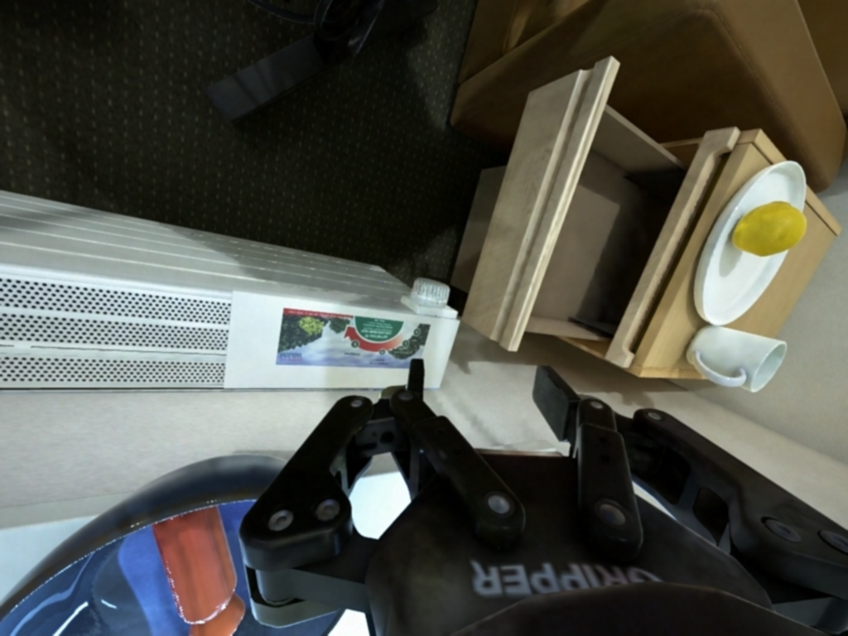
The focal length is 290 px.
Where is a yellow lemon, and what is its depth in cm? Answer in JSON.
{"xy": [753, 231], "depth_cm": 42.8}
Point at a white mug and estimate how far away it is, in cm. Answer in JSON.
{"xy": [714, 361], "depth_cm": 50.1}
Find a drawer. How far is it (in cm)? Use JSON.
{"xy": [631, 332], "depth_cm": 51.4}
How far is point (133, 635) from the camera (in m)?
0.195
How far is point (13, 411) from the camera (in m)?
0.258
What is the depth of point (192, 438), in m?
0.278
